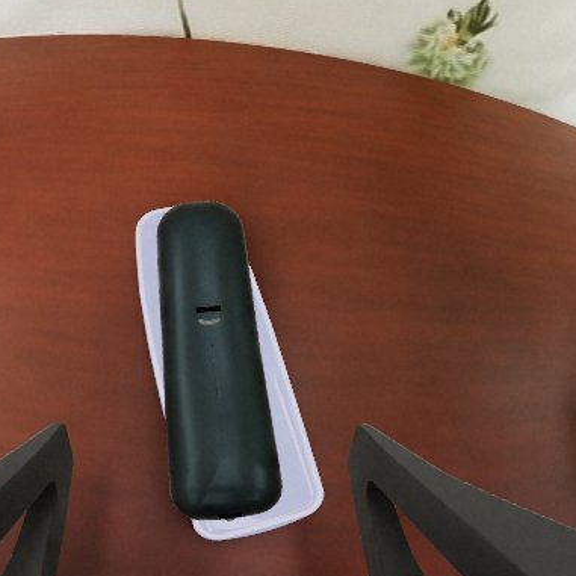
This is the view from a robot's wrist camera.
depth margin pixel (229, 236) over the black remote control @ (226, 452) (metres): 0.05
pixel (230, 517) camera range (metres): 0.14
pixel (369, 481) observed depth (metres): 0.10
